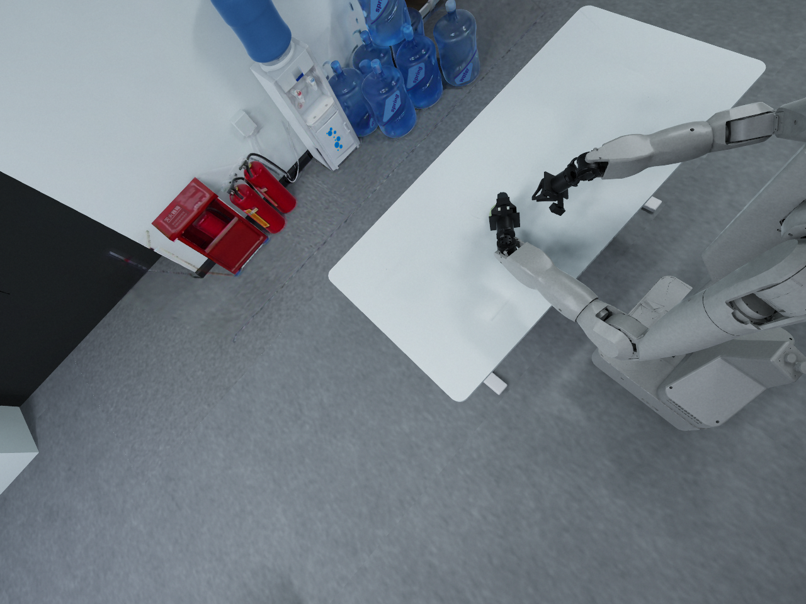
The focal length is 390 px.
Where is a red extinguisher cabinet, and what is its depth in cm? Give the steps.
Location: (183, 218)
Endpoints: (173, 200), (246, 261)
Size in pixels = √((246 - 173)² + (261 - 200)²) = 95 px
Real size ≈ 59.1 cm
Depth = focal length · real size / size in pixels = 390 · 59.1 / 95 = 242.6 cm
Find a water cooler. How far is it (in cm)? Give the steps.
Location: (310, 106)
Endpoints: (265, 90), (314, 56)
Size in pixels = √((314 - 265)² + (90 - 56)²) = 60 px
Real size ≈ 36.9 cm
Depth = focal length · real size / size in pixels = 390 · 36.9 / 60 = 239.8 cm
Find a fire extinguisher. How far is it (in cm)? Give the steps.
Location: (272, 191)
Endpoints: (246, 157), (295, 202)
Size in pixels = √((295 - 246)² + (202 - 157)²) = 67 px
Real size ≈ 47.6 cm
Depth = focal length · real size / size in pixels = 390 · 47.6 / 67 = 277.1 cm
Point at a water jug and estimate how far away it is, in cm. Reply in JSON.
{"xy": [424, 92], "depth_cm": 268.0}
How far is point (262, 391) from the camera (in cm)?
244.6
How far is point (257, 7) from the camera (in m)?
1.880
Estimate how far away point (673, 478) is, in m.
1.736
